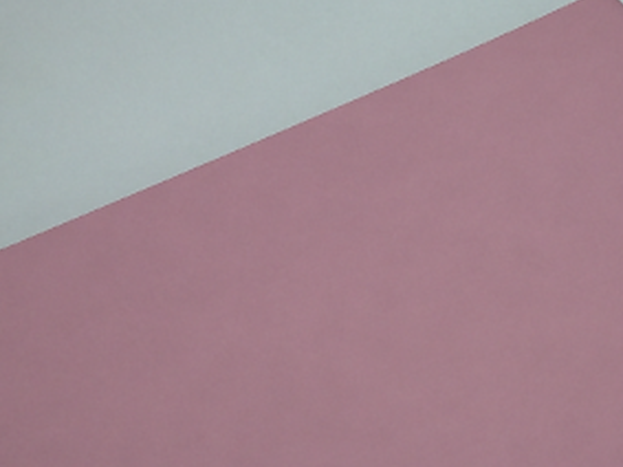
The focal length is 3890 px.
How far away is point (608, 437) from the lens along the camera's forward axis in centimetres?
40.7

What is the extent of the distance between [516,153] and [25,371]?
0.06 meters

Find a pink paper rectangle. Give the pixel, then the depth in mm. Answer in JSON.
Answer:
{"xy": [53, 402], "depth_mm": 414}

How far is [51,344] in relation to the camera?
420mm

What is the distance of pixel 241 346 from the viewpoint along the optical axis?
0.42 meters

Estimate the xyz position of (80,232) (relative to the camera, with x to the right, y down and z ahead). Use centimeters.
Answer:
(-2.6, 0.0, 43.3)

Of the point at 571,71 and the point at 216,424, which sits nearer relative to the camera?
the point at 216,424

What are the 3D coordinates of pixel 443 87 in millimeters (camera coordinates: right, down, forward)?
(15, -17, 449)

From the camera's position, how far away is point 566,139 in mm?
441

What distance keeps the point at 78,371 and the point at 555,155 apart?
6.2 centimetres

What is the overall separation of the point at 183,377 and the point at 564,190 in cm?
5.0

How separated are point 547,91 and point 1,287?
68mm

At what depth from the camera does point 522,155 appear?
439mm

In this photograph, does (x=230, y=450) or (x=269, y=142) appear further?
(x=269, y=142)

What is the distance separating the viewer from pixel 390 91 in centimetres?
44.8

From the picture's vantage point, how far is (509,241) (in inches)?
16.90

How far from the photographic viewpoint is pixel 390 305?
42.3 centimetres
